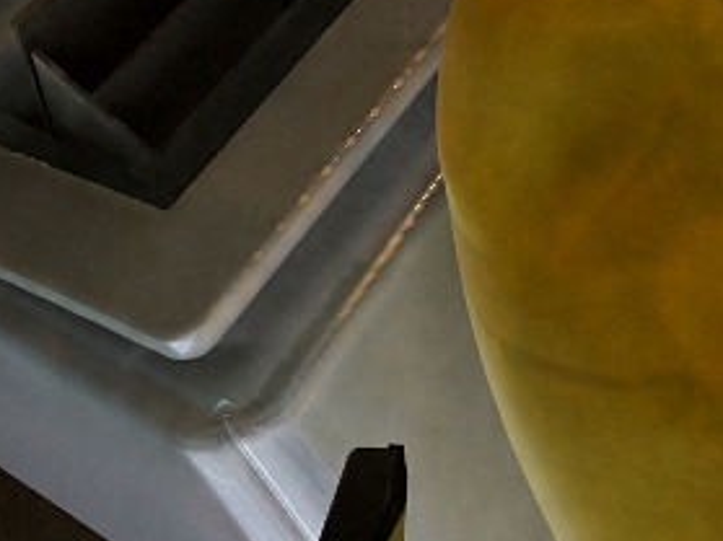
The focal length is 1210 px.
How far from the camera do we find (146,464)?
0.29 meters

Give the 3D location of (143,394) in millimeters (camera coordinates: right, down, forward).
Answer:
(-48, 28, 277)

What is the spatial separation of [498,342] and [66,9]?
6.48 inches

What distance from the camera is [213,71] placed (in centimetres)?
36.1

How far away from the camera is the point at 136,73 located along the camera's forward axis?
0.31 meters

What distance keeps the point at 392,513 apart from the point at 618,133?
0.07 meters

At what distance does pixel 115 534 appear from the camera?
35.7 centimetres

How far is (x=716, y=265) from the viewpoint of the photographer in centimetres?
14.0

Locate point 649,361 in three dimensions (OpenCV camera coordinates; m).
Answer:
(0.034, 0.011, 0.140)

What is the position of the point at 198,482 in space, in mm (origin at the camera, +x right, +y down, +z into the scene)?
(-36, 47, 274)

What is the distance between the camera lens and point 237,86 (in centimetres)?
32.4

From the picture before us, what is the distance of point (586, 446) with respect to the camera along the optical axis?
15.4cm

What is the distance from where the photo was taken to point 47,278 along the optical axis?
0.933 feet

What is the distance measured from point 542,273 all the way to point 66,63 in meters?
0.19

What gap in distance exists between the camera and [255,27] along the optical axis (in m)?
0.37
